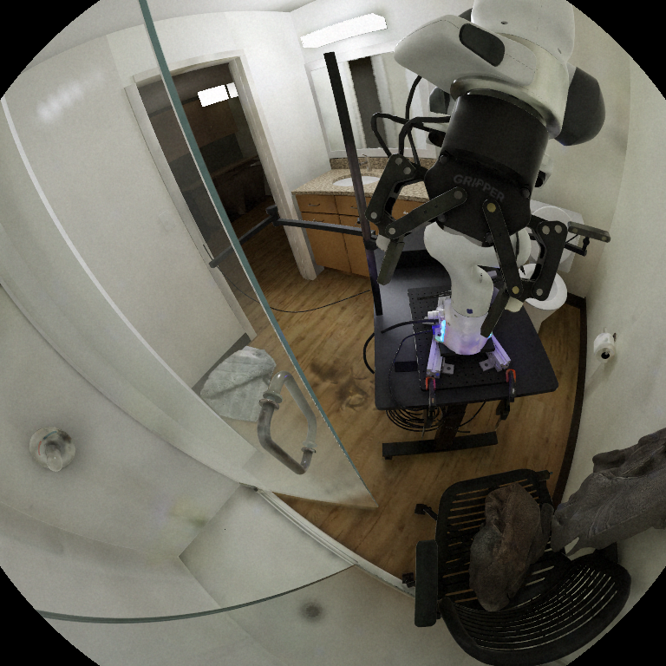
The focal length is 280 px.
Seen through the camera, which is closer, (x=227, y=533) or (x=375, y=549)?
(x=375, y=549)

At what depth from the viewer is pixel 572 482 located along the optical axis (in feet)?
2.686

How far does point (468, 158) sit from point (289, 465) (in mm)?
473

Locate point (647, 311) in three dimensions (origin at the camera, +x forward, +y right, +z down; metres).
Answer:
(0.607, 1.266, -0.086)

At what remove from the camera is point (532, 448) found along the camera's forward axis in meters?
1.151

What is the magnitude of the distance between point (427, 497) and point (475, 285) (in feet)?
3.572

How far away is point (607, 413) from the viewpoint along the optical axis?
2.520 ft

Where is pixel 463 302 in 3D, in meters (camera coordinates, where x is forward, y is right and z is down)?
(0.639, 0.323, -0.076)

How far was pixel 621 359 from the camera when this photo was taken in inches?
30.64

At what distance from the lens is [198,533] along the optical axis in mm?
1201

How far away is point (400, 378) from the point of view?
824 mm

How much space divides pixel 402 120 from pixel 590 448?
143.7 cm

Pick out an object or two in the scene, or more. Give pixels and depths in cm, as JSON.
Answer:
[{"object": "black chair", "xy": [473, 617], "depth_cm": 34.8}, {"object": "dark cloth", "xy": [493, 581], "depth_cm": 46.3}, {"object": "toilet roll", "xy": [607, 344], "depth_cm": 85.5}, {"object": "crumpled brown cloth", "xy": [499, 506], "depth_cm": 63.3}]

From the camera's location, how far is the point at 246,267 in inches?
8.44

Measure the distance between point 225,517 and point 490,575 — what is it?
136.3 centimetres

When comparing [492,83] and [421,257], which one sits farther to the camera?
[421,257]

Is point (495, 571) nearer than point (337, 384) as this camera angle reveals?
Yes

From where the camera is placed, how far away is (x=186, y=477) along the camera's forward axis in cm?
105.9
